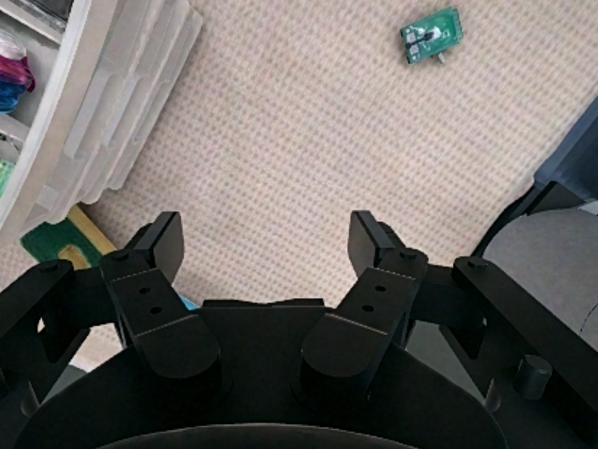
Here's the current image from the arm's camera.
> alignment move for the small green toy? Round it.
right by 6 inches and up by 4 inches
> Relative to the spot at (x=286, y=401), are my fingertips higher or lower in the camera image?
higher
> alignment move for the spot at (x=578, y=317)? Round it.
right by 11 inches and down by 6 inches
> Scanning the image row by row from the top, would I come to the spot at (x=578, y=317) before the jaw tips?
no
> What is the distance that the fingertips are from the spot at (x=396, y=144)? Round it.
12 inches
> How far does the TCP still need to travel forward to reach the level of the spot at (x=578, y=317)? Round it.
5 inches
